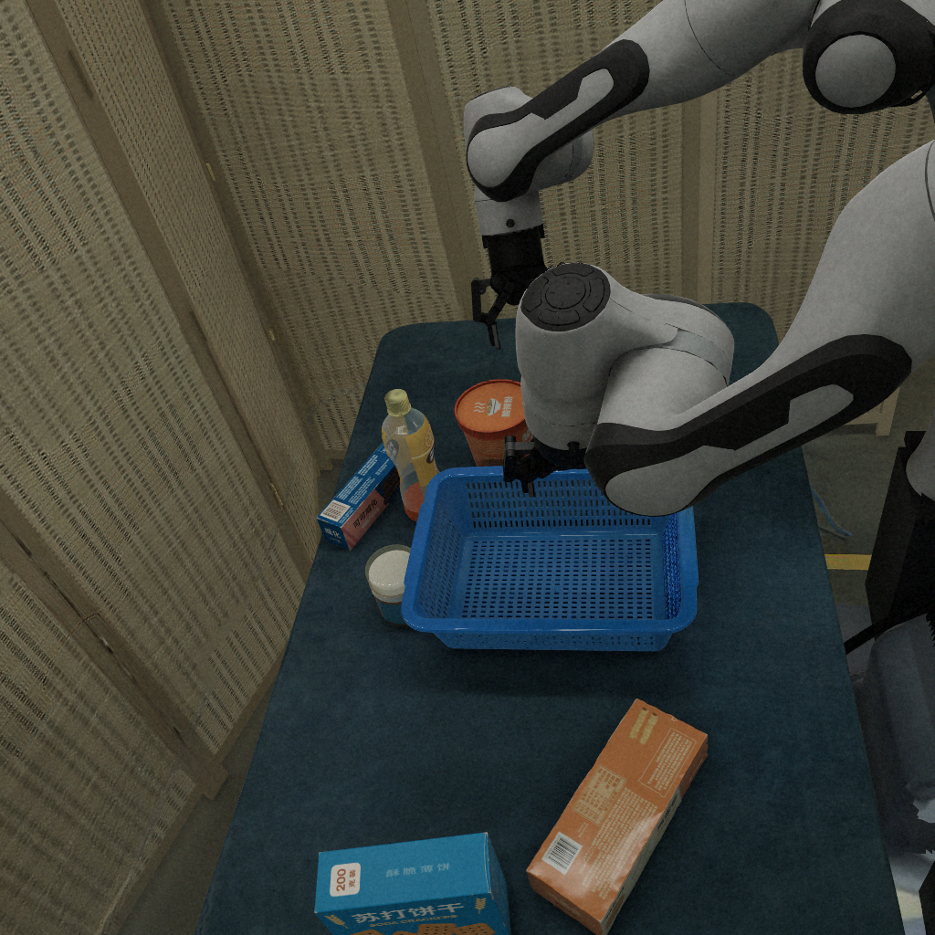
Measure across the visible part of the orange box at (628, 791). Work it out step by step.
Real span ≈ 23.2 cm
Opposite edges: (562, 910), (671, 715)
Apparent span = sqrt((671 - 562)^2 + (910 - 715)^2) = 223 px
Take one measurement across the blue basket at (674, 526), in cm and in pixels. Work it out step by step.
Real span ≈ 35.8 cm
Opposite edges: (409, 556), (697, 560)
Apparent span = sqrt((697 - 409)^2 + (560 - 556)^2) = 288 px
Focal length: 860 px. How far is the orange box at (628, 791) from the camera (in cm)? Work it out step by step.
Distance from the camera = focal length * real span / apparent span = 860 * 23.2 / 223 = 89.5 cm
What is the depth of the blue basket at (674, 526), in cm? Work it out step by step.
Distance from the camera = focal length * real span / apparent span = 860 * 35.8 / 288 = 106.9 cm
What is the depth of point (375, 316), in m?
2.10
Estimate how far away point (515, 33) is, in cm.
160.1
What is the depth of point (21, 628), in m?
1.33
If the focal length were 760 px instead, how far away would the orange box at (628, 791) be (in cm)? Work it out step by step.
Distance from the camera = focal length * real span / apparent span = 760 * 23.2 / 223 = 79.1 cm
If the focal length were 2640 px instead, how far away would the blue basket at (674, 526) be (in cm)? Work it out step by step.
Distance from the camera = focal length * real span / apparent span = 2640 * 35.8 / 288 = 328.2 cm
